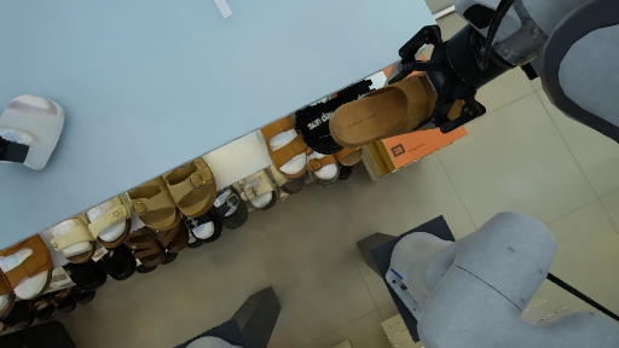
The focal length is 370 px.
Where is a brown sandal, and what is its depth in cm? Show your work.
Position in the image: (268, 133)
Endpoints: (269, 157), (303, 141)
Apparent span = √((303 − 269)² + (157 − 141)²) = 38 px
Physical span ≈ 9.0 cm
Distance from the camera = focal length × physical span ÷ apparent span = 370 × 9.0 ÷ 38 = 87.6 cm
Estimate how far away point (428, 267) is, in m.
0.662
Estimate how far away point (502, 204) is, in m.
1.769
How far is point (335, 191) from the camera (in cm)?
178.8
